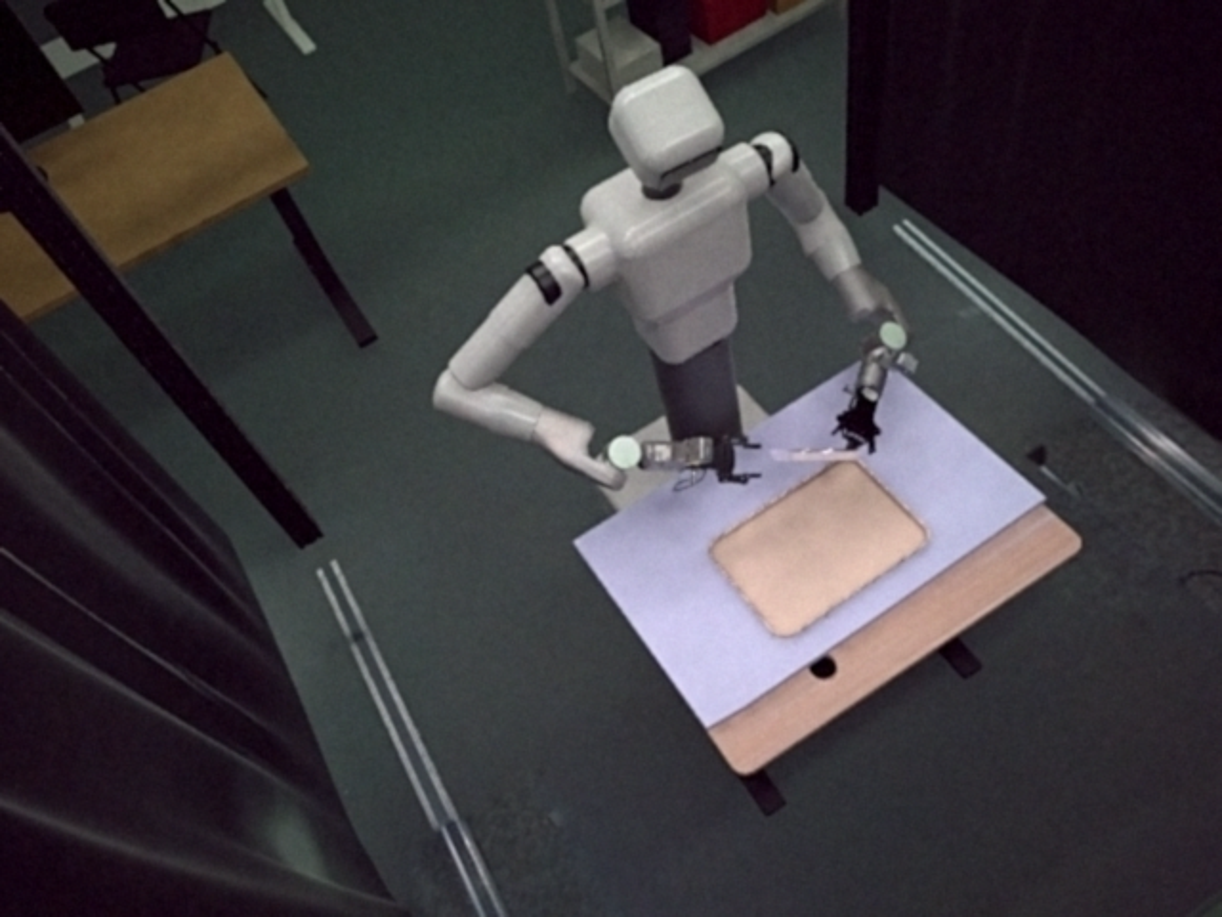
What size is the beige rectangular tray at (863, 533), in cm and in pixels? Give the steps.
Actual size ≈ 37.6 cm
Opposite edges: (741, 596), (892, 492)
Apparent size = √((892 − 741)² + (596 − 492)²) = 183 px
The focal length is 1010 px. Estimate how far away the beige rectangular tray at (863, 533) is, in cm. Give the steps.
Depth = focal length × actual size ÷ apparent size = 1010 × 37.6 ÷ 183 = 207.5 cm
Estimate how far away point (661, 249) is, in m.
1.714
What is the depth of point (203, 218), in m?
2.721
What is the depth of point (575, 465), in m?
1.826
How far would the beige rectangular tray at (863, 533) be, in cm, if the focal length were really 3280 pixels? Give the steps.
Depth = focal length × actual size ÷ apparent size = 3280 × 37.6 ÷ 183 = 673.9 cm
